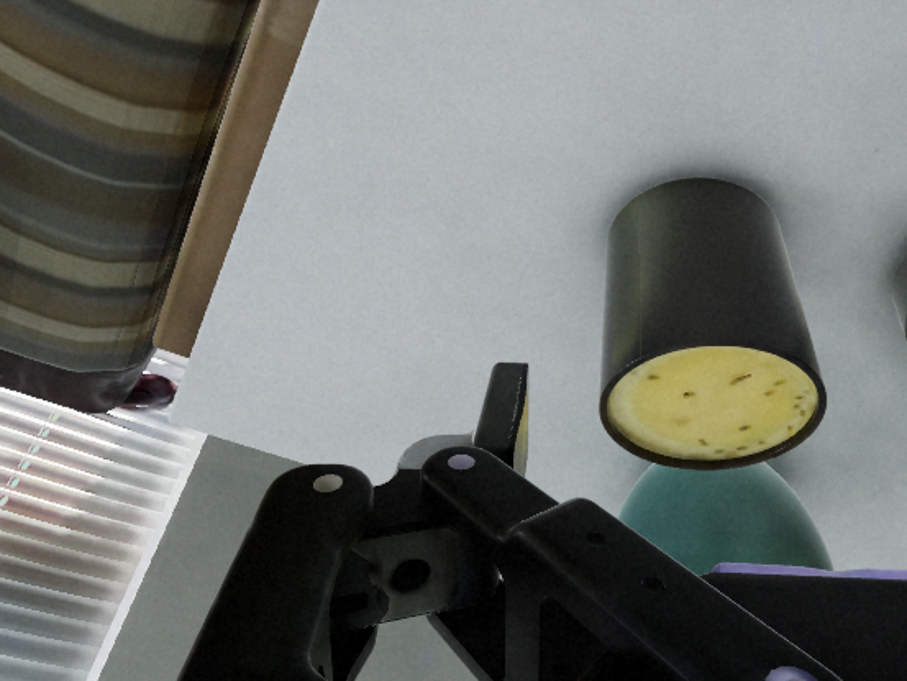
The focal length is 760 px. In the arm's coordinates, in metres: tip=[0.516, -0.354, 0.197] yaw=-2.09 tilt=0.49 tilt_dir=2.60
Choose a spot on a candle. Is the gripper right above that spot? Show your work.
Candle: pixel (704, 292)
Spot straight below the gripper: (674, 19)
Offset right in the picture ≈ 0.016 m
Offset up in the picture ≈ -0.072 m
Picture right, in the arm's axes = (cos(yaw), sin(yaw)) = (cos(-2.09), sin(-2.09)) = (-0.496, -0.868)
Picture up, in the arm's axes = (-sin(yaw), cos(yaw)) = (0.868, -0.496)
Move = offset right * picture right + offset up * picture up = 0.016 * (-0.496, -0.868) + (-0.072) * (0.868, -0.496) = (-0.070, 0.022) m
Target = tip + move = (0.516, -0.354) + (-0.070, 0.022) = (0.446, -0.332) m
Length of the move = sqrt((-0.070)^2 + 0.022^2) = 0.073 m
Lined up (within 0.02 m)? 0.073 >= 0.02, so no
